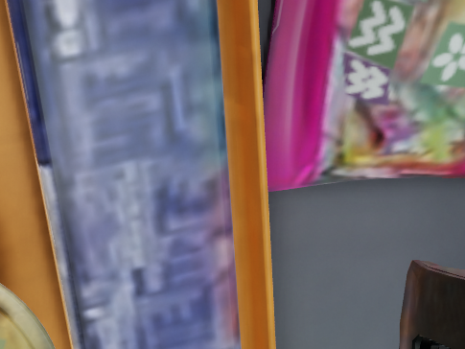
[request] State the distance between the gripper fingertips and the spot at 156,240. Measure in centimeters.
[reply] 18.2 cm.
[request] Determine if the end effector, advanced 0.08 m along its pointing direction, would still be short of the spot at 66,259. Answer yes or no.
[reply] Yes.
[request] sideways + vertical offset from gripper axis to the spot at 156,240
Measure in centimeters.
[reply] Right by 0.6 cm, down by 6.6 cm.
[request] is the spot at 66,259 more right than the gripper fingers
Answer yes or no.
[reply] No.
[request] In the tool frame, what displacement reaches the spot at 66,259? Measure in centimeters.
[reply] Left by 2.7 cm, down by 7.1 cm, forward by 16.2 cm.
